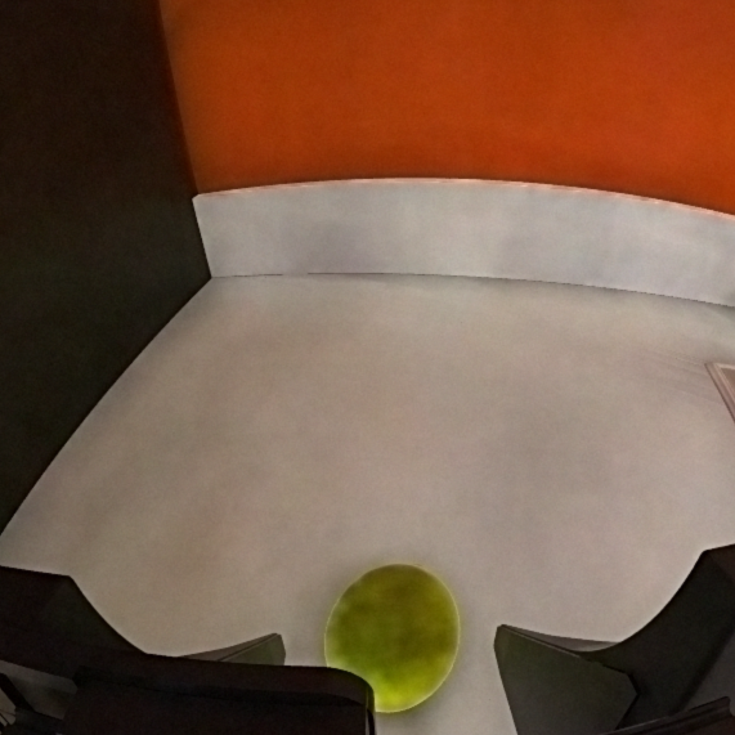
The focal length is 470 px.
Could you tell me how far to the left or right the spot at pixel <21, 252> is from the fingers (centimeters)? A rough figure will do.
=> 26 centimetres left
Tell me the sideways offset of the spot at pixel <525, 617> relative to the end effector. I need it in centimeters. A rough figure will do.
=> 7 centimetres right
Need depth of the spot at pixel <21, 252> from the camera. I need it in centimeters. A rough figure will do.
=> 26 centimetres
How far to go forward till I'm level with the spot at pixel <525, 617> (centimeters)? A rough figure will do.
=> 4 centimetres
vertical offset, wrist-cam image, gripper line to the spot at pixel <21, 252>
I need it in centimeters. A rough figure will do.
=> 13 centimetres up
